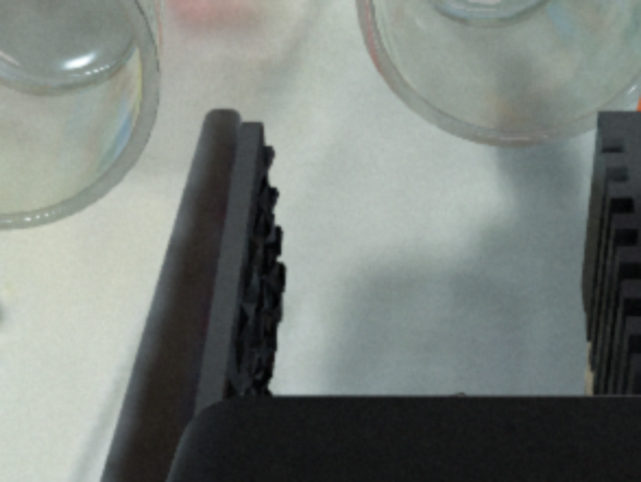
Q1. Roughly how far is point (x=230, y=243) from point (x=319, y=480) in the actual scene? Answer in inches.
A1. Approx. 2.6 in

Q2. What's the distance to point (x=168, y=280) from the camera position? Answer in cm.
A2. Approx. 11.9 cm

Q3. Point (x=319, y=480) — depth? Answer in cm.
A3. Approx. 5.6 cm

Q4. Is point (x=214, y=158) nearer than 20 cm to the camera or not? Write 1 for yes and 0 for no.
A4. 1

